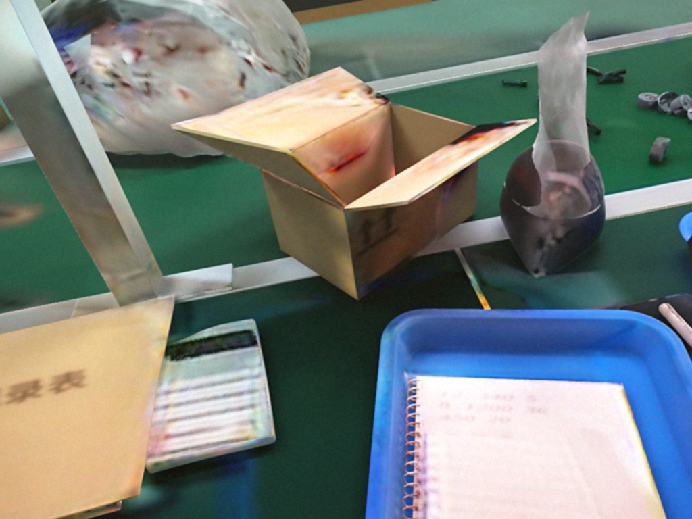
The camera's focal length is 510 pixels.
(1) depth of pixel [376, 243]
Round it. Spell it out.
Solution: Forty-seven centimetres.
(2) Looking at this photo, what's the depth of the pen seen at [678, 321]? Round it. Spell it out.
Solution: Forty-one centimetres.
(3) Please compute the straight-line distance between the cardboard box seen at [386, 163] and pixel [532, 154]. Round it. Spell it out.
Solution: Nineteen centimetres.
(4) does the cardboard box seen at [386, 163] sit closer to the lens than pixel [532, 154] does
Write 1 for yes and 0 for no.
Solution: 0
